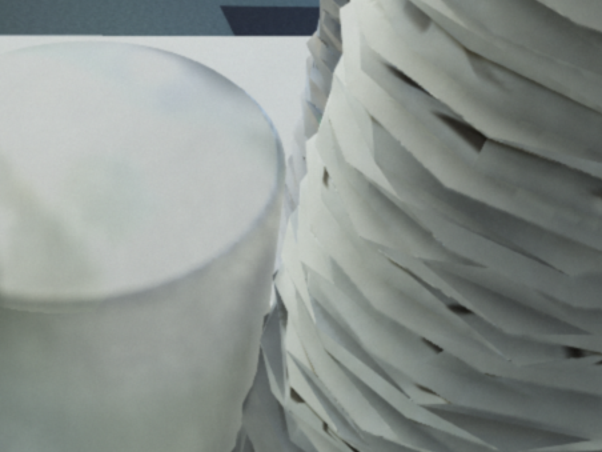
Query: Depth to the spot at pixel (561, 96), please. In mm, please. Return JSON.
Result: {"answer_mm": 102}
Query: More than 200mm between the camera and the spot at pixel (382, 159)? Return JSON.
Result: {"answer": false}
Query: From where this photo was taken, how far away is the spot at pixel (570, 156) (mm)? Return JSON.
Result: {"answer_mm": 103}
Query: Distance of the spot at pixel (279, 419) from the lens (mm)? Return JSON.
Result: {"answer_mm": 178}
Query: If I'm looking through this camera, how far away is the spot at pixel (422, 24) (mm)? Return JSON.
Result: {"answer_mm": 112}
Query: For this image, determine the depth of the spot at pixel (40, 339). In mm, please. Return JSON.
Result: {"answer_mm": 158}
